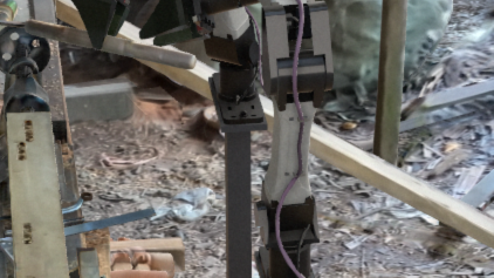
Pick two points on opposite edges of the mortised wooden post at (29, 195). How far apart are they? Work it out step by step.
True size ≈ 7.0 cm
Edges: (10, 196), (59, 194)
Size in the image = √((59 - 10)² + (196 - 194)²) = 49 px
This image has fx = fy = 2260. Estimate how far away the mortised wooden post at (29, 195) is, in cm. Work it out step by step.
Distance from the camera = focal length · true size / size in the image = 2260 · 7.0 / 49 = 322.9 cm
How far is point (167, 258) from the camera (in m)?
4.499
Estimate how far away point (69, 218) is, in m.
3.588
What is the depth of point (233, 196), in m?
4.034
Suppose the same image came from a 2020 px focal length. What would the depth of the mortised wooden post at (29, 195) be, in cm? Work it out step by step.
Distance from the camera = focal length · true size / size in the image = 2020 · 7.0 / 49 = 288.6 cm
